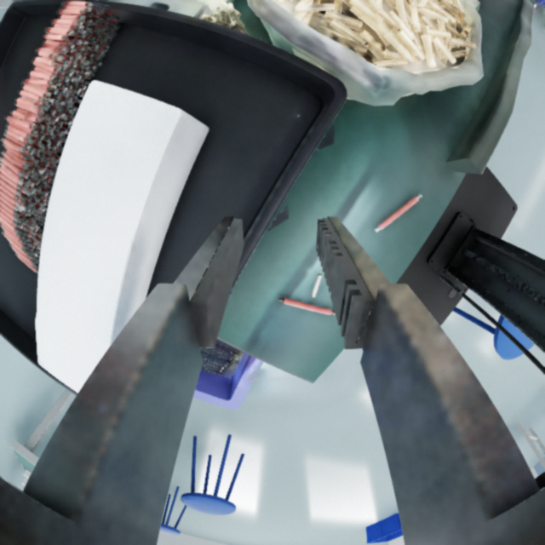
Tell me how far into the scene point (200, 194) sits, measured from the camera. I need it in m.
0.170
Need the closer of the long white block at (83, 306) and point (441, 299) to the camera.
long white block at (83, 306)
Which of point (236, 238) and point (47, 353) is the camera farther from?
point (47, 353)
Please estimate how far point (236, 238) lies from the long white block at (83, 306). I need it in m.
0.127
